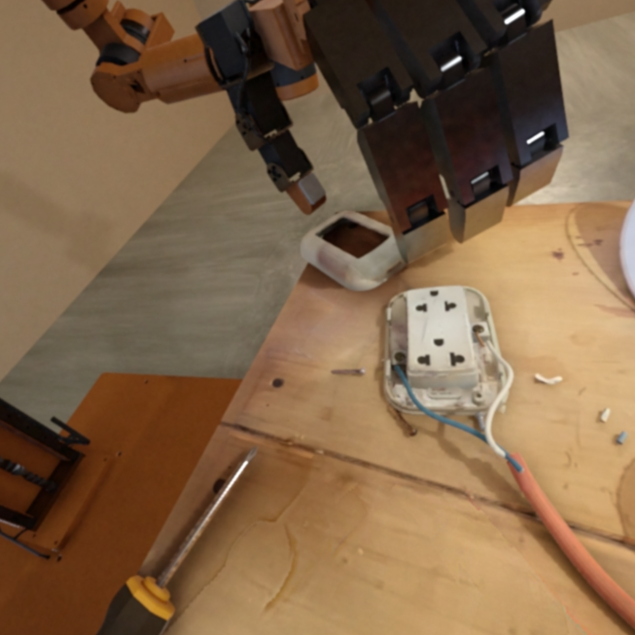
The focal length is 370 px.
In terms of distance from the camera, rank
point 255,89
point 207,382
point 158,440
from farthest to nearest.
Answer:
point 207,382, point 158,440, point 255,89

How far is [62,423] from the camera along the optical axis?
0.674 metres

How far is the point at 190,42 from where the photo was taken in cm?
46.5

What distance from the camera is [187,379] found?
84.8 centimetres

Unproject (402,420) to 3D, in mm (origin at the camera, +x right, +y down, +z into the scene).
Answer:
(46, 56, 202)

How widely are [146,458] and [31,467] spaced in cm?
19.6

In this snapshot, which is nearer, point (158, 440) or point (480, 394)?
point (480, 394)

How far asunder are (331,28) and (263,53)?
0.126 m

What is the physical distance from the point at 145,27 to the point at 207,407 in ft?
2.264

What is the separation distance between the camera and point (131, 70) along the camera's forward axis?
0.515m

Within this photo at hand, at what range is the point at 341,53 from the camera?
0.187m

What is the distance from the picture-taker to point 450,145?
200mm

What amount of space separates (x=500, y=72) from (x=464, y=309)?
127mm

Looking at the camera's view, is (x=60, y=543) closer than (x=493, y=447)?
No

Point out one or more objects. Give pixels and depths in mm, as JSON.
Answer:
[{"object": "white outlet cover plate", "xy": [361, 269], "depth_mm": 279}]

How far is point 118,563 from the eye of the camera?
0.603m

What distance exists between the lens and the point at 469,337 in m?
0.207

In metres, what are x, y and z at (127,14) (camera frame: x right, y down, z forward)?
(-0.304, -0.484, 0.561)
